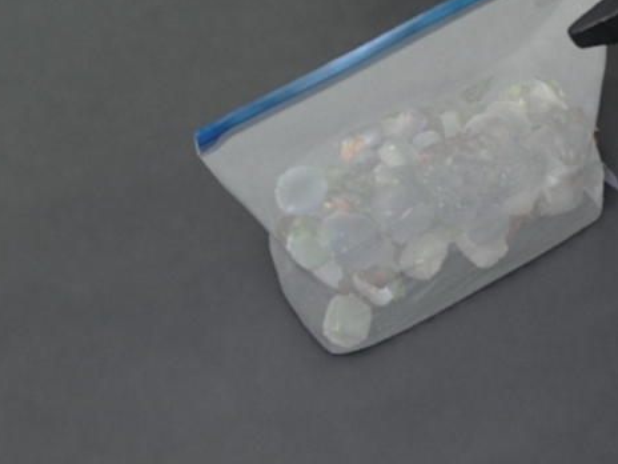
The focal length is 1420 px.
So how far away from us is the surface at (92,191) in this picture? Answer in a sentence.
It's about 69.6 cm away.
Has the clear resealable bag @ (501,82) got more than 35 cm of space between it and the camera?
Yes
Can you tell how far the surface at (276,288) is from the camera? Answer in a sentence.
The depth is 65.0 cm.
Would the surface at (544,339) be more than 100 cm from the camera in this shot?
No
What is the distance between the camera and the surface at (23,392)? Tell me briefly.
Somewhere near 63.3 cm.
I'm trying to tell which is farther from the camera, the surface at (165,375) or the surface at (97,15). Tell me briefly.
Farther: the surface at (97,15)
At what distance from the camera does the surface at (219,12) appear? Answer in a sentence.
That's 75.8 cm.
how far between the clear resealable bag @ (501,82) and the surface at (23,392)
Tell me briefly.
About 25.1 cm.
